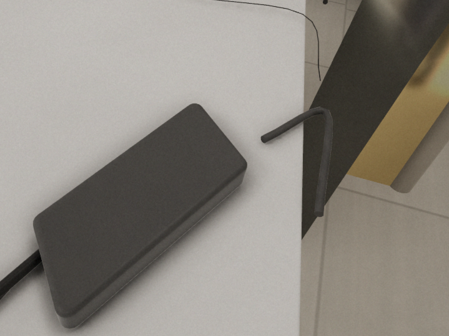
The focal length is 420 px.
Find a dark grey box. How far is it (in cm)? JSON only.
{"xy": [190, 153], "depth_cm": 17.8}
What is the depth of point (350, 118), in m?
0.686
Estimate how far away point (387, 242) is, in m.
1.025
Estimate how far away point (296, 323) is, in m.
0.148
